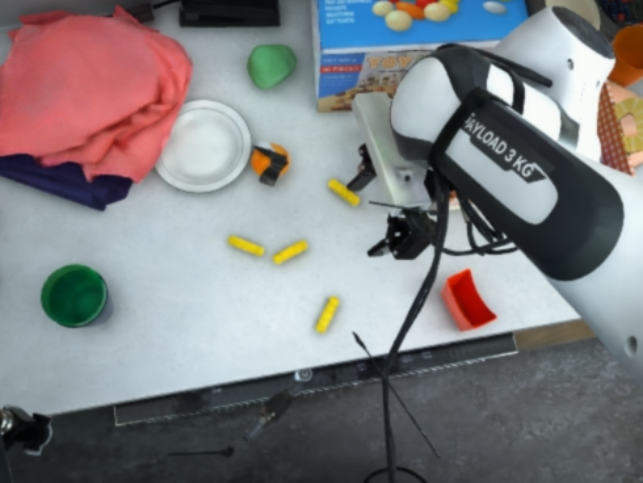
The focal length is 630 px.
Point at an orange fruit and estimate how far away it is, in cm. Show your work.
Location: (273, 162)
Edges: (261, 183), (274, 144)
Apparent size = sqrt((274 - 261)^2 + (183 - 144)^2) = 41 px
True size ≈ 6.0 cm
Distance = focal length * true size / apparent size = 630 * 6.0 / 41 = 92.2 cm
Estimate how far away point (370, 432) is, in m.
1.673
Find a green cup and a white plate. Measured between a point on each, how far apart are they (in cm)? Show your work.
Green cup: pixel (67, 292), depth ≈ 85.4 cm
White plate: pixel (198, 145), depth ≈ 97.4 cm
Difference in the image plane ≈ 26.4 cm
Depth difference = 97.4 - 85.4 = 12.0 cm
Distance = sqrt(difference in the image plane^2 + depth difference^2) = sqrt(26.4^2 + 12.0^2) = 29.0 cm
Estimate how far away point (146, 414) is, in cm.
90.7
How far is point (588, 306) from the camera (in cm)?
34.4
